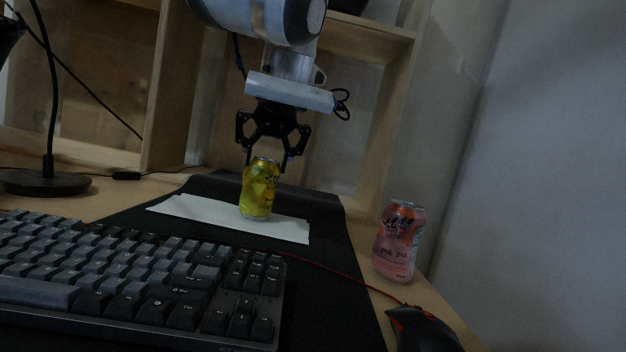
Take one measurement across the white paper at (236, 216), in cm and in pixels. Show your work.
True size ≈ 28.7 cm
Opposite edges: (164, 201), (308, 232)
Size in the image = √((308 - 164)² + (232 - 201)²) = 147 px
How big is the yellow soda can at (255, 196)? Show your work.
True size ≈ 12.1 cm
Opposite edges: (250, 218), (265, 158)
Size in the image = √((265 - 250)² + (218 - 158)²) = 62 px
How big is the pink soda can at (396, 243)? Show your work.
True size ≈ 12.7 cm
Opposite edges: (387, 280), (408, 201)
Size in the image = √((408 - 387)² + (280 - 201)²) = 82 px
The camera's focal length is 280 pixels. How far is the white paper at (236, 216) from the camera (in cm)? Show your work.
Depth = focal length · true size / size in the image = 280 · 28.7 / 147 = 54.7 cm
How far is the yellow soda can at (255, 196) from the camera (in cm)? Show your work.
Depth = focal length · true size / size in the image = 280 · 12.1 / 62 = 54.6 cm
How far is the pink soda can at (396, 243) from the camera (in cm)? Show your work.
Depth = focal length · true size / size in the image = 280 · 12.7 / 82 = 43.4 cm
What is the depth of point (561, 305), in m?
0.561
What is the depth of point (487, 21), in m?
0.949
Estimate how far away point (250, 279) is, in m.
0.282
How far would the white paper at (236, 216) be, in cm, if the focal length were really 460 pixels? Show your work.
Depth = focal length · true size / size in the image = 460 · 28.7 / 147 = 89.8 cm
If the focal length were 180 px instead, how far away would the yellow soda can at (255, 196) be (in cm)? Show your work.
Depth = focal length · true size / size in the image = 180 · 12.1 / 62 = 35.1 cm
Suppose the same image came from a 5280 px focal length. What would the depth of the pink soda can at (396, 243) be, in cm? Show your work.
Depth = focal length · true size / size in the image = 5280 · 12.7 / 82 = 817.8 cm
